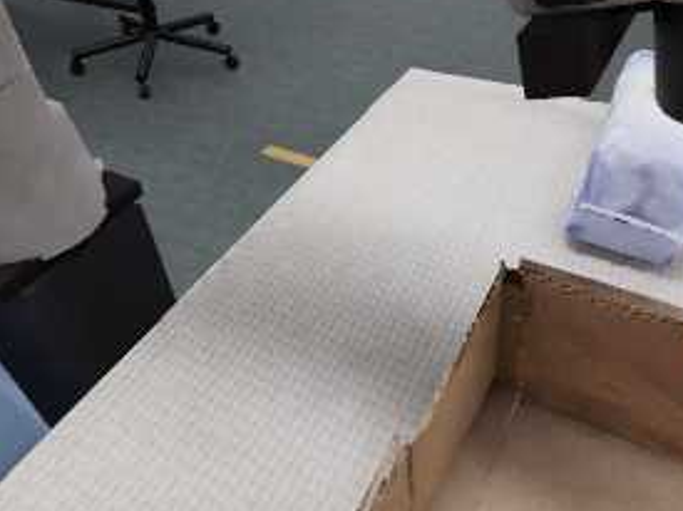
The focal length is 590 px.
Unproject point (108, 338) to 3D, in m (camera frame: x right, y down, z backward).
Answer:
(-0.232, 0.087, -0.623)

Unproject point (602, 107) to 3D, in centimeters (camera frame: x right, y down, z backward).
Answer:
(32.3, -17.9, -71.2)

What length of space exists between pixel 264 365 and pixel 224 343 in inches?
1.59

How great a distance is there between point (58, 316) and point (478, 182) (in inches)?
16.56

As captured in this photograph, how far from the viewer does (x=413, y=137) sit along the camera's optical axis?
2.231ft

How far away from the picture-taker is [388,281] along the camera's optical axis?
1.675 ft

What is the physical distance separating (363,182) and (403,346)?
0.220 metres

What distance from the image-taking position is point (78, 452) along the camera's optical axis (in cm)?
40.7

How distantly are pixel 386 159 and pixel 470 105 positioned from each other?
0.519ft

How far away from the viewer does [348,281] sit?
0.513 metres

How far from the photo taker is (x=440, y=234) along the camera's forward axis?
0.553m

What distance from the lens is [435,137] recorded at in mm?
678

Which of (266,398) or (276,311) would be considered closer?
(266,398)

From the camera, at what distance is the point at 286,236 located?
1.843 ft

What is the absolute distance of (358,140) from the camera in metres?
0.681

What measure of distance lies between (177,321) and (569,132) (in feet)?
1.568

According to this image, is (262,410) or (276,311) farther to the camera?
(276,311)

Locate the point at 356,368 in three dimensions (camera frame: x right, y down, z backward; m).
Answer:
(0.014, 0.086, -0.444)

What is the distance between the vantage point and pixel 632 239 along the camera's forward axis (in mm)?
491

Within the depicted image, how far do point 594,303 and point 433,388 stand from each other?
14.2cm
